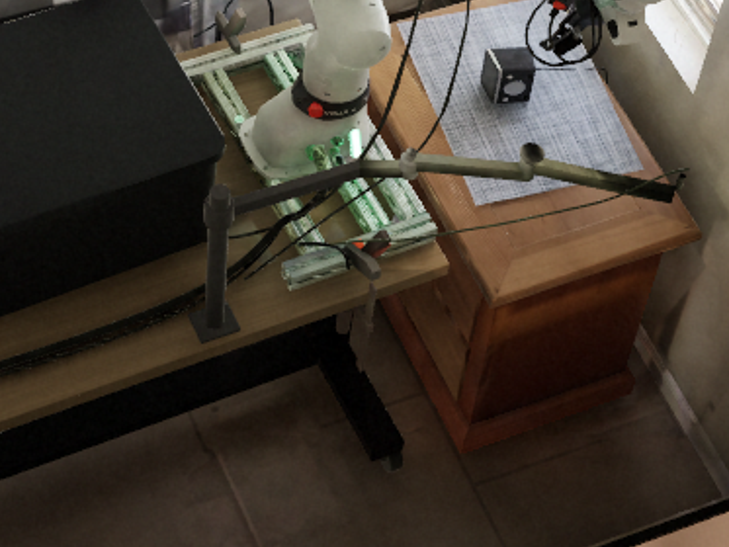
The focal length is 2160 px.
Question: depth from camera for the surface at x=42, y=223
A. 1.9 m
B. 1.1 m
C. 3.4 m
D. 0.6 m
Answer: C

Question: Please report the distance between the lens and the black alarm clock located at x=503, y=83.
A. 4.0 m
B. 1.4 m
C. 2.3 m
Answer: A

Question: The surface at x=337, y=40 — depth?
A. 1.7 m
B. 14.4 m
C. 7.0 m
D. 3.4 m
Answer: D

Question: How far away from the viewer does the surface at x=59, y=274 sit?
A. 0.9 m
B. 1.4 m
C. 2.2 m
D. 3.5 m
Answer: D

